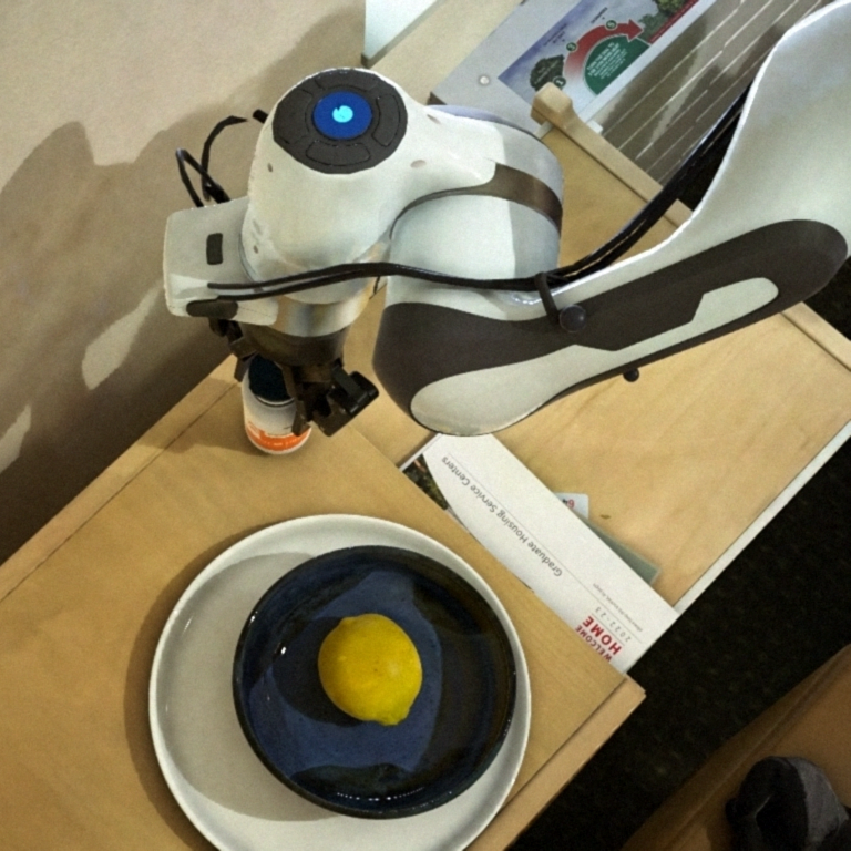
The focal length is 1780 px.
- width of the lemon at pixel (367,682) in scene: 7.2 centimeters
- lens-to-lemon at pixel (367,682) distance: 117.5 centimeters
